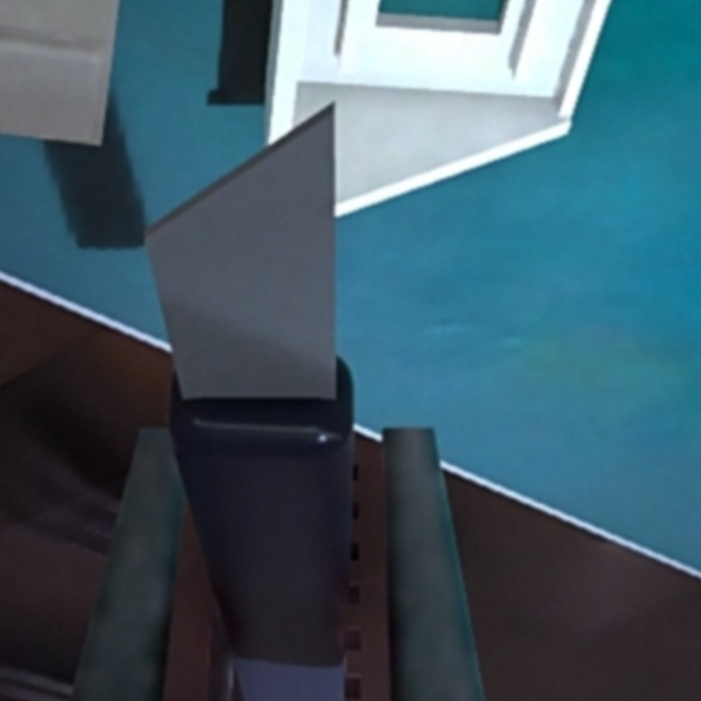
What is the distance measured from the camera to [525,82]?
228 mm

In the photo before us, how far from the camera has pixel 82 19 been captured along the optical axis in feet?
0.484

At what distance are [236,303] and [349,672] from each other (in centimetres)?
4.4

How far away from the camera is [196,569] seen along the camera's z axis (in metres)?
0.114

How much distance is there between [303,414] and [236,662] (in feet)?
0.182

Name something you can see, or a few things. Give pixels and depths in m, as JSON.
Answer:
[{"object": "craft knife", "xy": [290, 416], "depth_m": 0.080}]

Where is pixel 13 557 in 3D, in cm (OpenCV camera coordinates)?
(-37.2, 22.7, 171.4)

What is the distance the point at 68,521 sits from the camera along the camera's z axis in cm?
163.9

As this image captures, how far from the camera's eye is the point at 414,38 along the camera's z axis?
0.720 feet

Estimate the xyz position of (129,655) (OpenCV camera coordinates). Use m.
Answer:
(-0.015, 0.021, 0.107)

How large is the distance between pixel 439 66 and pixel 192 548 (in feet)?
0.413

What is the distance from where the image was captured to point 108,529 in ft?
5.342

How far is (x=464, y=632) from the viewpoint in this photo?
109 mm

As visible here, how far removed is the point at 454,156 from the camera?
22.2 cm
